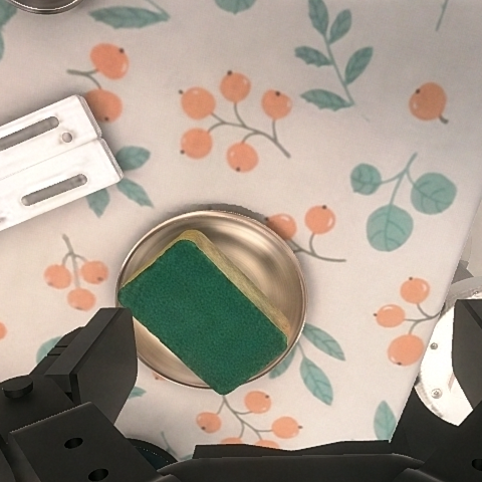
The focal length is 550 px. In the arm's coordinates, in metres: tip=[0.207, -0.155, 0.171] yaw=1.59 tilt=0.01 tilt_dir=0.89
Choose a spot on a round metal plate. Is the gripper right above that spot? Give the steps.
Round metal plate: at (233, 236)
Spot straight below the gripper: (290, 176)
Gap right in the picture: about -0.042 m
Gap up in the picture: about -0.041 m
Picture right, in the arm's axes = (cos(yaw), sin(yaw)) = (cos(1.59), sin(1.59)) = (-0.019, 1.000)
Picture up, in the arm's axes = (-sin(yaw), cos(yaw)) = (-1.000, -0.019)
Move = gap right * picture right + gap up * picture up = -0.042 * (-0.019, 1.000) + (-0.041) * (-1.000, -0.019) = (0.042, -0.041) m
Target = tip + move = (0.207, -0.155) + (0.042, -0.041) = (0.249, -0.196) m
Distance to move = sqrt(0.042^2 + (-0.041)^2) = 0.059 m
Lined up (within 0.02 m)? 0.059 >= 0.02, so no
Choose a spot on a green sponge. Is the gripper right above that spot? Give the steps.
Green sponge: at (224, 326)
Spot straight below the gripper: (290, 176)
Gap right in the picture: about -0.048 m
Gap up in the picture: about -0.097 m
Picture right, in the arm's axes = (cos(yaw), sin(yaw)) = (cos(1.59), sin(1.59)) = (-0.019, 1.000)
Picture up, in the arm's axes = (-sin(yaw), cos(yaw)) = (-1.000, -0.019)
Move = gap right * picture right + gap up * picture up = -0.048 * (-0.019, 1.000) + (-0.097) * (-1.000, -0.019) = (0.098, -0.046) m
Target = tip + move = (0.207, -0.155) + (0.098, -0.046) = (0.305, -0.201) m
Distance to move = sqrt(0.098^2 + (-0.046)^2) = 0.108 m
Lined up (within 0.02 m)? 0.108 >= 0.02, so no
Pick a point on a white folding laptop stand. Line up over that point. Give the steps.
White folding laptop stand: at (28, 175)
Spot straight below the gripper: (290, 176)
Gap right in the picture: about -0.171 m
Gap up in the picture: about 0.007 m
Picture right, in the arm's axes = (cos(yaw), sin(yaw)) = (cos(1.59), sin(1.59)) = (-0.019, 1.000)
Picture up, in the arm's axes = (-sin(yaw), cos(yaw)) = (-1.000, -0.019)
Move = gap right * picture right + gap up * picture up = -0.171 * (-0.019, 1.000) + 0.007 * (-1.000, -0.019) = (-0.004, -0.171) m
Target = tip + move = (0.207, -0.155) + (-0.004, -0.171) = (0.203, -0.326) m
Distance to move = sqrt((-0.004)^2 + (-0.171)^2) = 0.171 m
Lined up before the move (within 0.02 m)? 0.171 >= 0.02, so no
